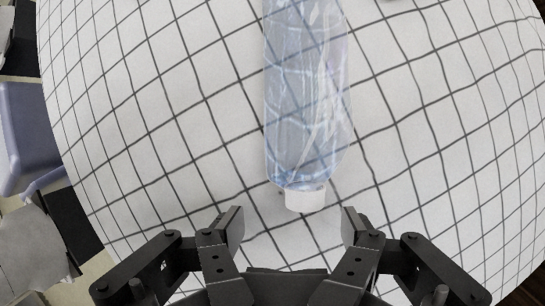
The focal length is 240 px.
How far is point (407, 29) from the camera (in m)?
0.20
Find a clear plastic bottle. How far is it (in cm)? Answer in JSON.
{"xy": [305, 101], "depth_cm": 17.1}
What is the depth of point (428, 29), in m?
0.20
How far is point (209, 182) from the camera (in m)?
0.22
